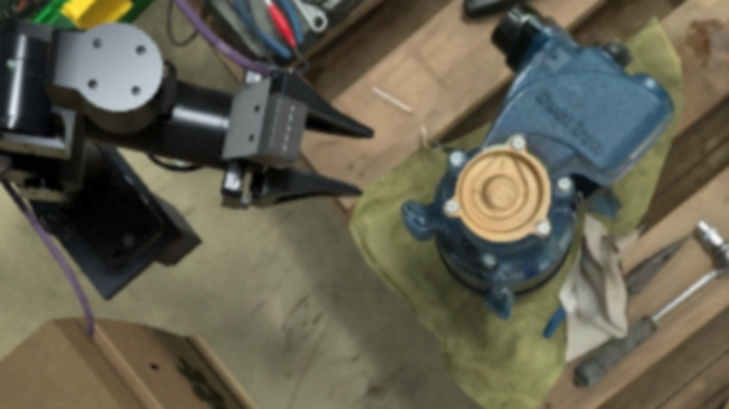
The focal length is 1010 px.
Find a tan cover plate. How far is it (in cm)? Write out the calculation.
Position in the image: (499, 181)
Opposite edges: (486, 239), (530, 155)
Size in pixels = √((530 - 486)² + (239 - 155)²) = 95 px
Actual size ≈ 7.4 cm
Depth = focal length × actual size / size in pixels = 1010 × 7.4 / 95 = 78.7 cm
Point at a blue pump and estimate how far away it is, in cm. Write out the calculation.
Position in the image: (570, 112)
Opposite edges: (443, 261), (610, 38)
Size in pixels = √((610 - 443)² + (261 - 38)²) = 279 px
Actual size ≈ 22.1 cm
Depth = focal length × actual size / size in pixels = 1010 × 22.1 / 279 = 80.0 cm
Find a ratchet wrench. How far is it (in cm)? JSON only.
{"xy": [645, 325], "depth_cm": 93.1}
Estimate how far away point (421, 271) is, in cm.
98.1
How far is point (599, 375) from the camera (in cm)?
93.7
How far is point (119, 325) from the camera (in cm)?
102.7
